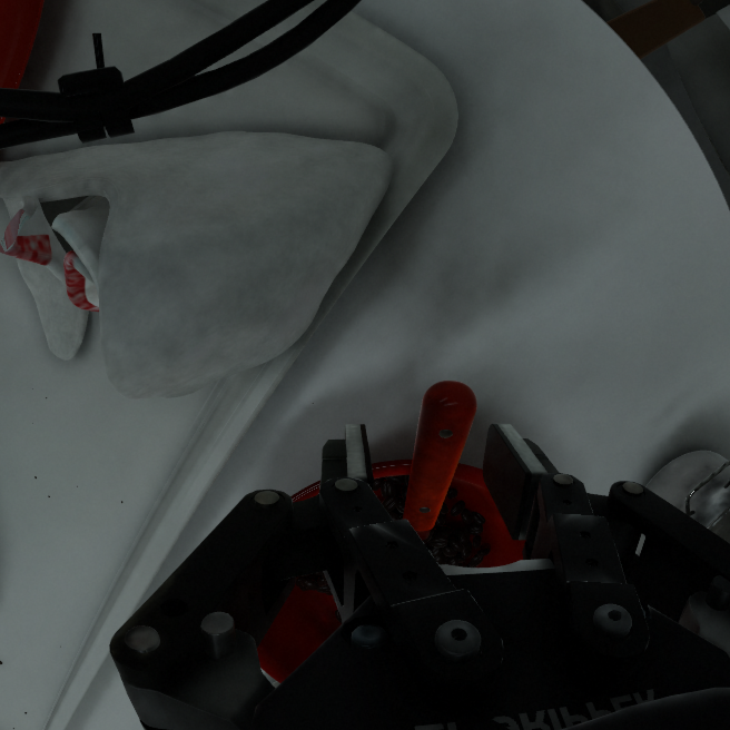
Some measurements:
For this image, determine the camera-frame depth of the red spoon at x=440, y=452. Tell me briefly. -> 174 millimetres, roughly.
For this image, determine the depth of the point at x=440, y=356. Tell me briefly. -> 251 millimetres, roughly.
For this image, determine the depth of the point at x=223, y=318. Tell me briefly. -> 158 millimetres, roughly.
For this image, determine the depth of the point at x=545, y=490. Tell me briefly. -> 120 millimetres, roughly.
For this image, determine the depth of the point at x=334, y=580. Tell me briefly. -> 116 millimetres, roughly.
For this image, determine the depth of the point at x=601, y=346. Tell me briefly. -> 255 millimetres, roughly.
